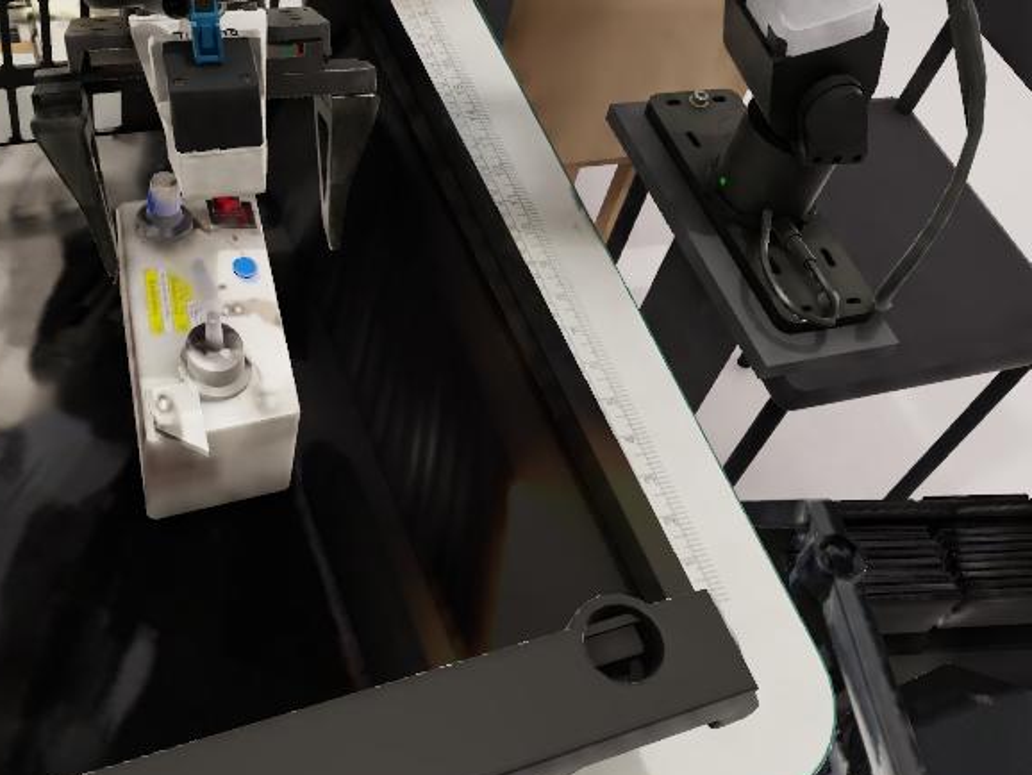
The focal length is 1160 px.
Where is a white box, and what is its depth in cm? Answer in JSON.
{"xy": [238, 366], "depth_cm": 47.8}
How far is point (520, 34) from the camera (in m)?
1.250
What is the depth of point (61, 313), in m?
0.565
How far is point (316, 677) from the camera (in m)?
0.483
